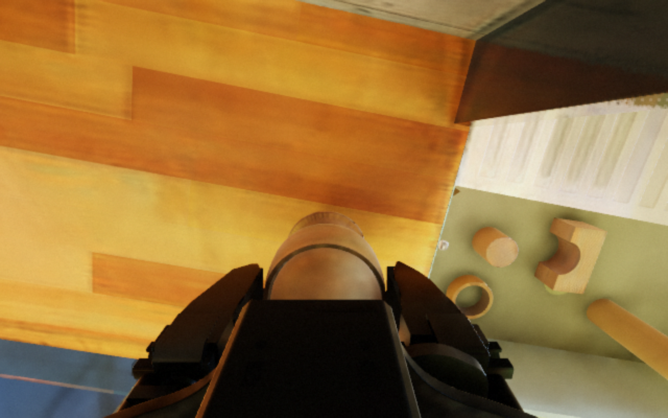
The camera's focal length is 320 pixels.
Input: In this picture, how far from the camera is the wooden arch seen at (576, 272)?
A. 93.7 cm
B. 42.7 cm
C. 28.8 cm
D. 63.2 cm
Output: C
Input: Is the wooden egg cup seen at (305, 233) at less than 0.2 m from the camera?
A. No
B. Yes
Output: B
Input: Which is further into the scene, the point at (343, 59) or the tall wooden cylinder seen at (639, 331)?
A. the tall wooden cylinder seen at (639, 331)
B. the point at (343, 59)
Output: A
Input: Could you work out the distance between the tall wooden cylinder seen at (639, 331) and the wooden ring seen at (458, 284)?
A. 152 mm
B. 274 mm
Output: A
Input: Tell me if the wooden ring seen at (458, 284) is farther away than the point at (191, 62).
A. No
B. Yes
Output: B
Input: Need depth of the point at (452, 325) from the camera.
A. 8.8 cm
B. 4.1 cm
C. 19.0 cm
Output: A
